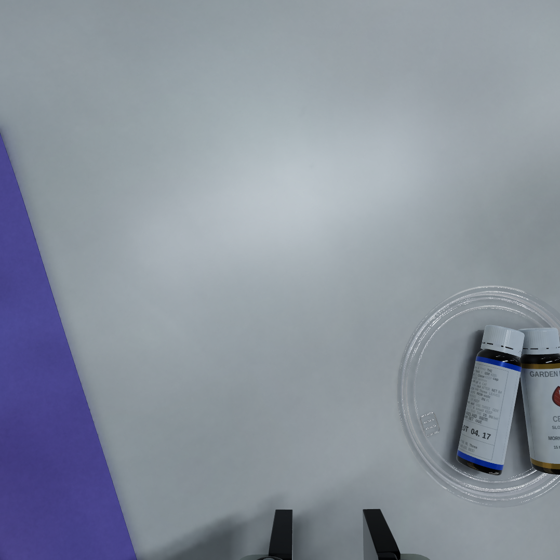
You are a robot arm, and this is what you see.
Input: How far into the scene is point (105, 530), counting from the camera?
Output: 9.5 inches
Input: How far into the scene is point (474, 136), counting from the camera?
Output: 11.3 inches
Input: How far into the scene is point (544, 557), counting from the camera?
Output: 10.6 inches
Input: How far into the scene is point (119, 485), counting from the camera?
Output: 9.7 inches
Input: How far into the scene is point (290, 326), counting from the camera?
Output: 10.4 inches
